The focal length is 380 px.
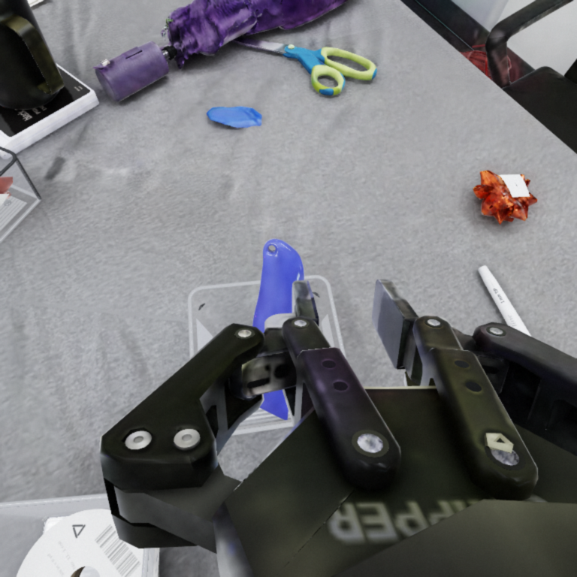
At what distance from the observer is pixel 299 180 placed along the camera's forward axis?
416 millimetres

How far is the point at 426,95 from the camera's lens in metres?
0.495

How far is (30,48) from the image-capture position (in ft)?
1.114

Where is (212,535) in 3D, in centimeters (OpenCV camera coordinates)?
(-1.5, 4.7, 7.3)

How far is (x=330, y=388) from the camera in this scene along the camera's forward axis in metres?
0.089

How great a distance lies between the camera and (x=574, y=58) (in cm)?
143.7

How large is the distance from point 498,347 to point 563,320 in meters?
0.319

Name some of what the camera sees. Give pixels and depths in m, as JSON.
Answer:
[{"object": "white marker", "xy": [497, 296], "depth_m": 0.360}, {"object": "copper-orange bow", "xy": [501, 200], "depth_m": 0.369}, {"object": "purple umbrella", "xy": [139, 65], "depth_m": 0.429}]

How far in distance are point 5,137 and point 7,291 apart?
171 millimetres

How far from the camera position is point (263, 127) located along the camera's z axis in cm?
44.7

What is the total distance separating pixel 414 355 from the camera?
131 mm

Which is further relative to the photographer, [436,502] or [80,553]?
[80,553]

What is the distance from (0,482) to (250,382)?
0.885 ft

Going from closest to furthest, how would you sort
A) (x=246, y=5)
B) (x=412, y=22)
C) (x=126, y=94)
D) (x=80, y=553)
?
(x=80, y=553) → (x=126, y=94) → (x=246, y=5) → (x=412, y=22)

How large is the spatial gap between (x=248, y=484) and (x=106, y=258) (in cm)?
33.5

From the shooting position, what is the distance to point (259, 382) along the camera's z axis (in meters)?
0.122

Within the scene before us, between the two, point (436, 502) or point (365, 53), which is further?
point (365, 53)

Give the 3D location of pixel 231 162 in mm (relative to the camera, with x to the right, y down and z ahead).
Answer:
(-62, -137, 417)
